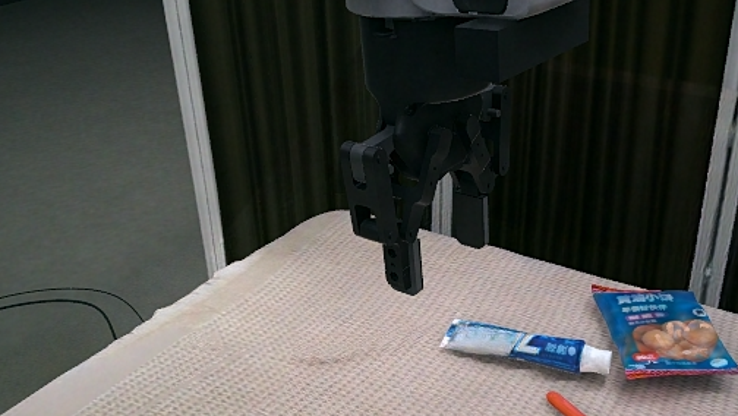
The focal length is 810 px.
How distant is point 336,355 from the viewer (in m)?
0.94

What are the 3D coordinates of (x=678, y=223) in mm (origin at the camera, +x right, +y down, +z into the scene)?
(518, 26, 1342)

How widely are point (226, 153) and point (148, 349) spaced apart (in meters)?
0.53

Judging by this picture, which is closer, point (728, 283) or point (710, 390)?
point (710, 390)

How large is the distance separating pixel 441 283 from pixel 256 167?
0.51 m

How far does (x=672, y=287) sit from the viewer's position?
142.1cm

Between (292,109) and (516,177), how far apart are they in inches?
16.42

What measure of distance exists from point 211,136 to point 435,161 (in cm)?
99.8

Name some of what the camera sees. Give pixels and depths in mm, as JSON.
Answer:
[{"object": "blue snack bag", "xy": [656, 322], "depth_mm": 903}]

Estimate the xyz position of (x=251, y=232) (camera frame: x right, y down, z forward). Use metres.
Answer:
(-0.218, 0.045, 1.502)

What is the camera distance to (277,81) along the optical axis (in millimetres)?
1376

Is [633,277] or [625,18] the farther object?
[633,277]

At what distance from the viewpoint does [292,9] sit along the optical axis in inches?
51.93

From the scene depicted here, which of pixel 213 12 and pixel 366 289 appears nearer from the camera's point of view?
pixel 366 289

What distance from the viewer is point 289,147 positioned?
4.707ft

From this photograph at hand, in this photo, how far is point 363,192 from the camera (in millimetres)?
445

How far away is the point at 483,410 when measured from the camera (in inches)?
33.17

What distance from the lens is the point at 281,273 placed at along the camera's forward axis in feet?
3.65
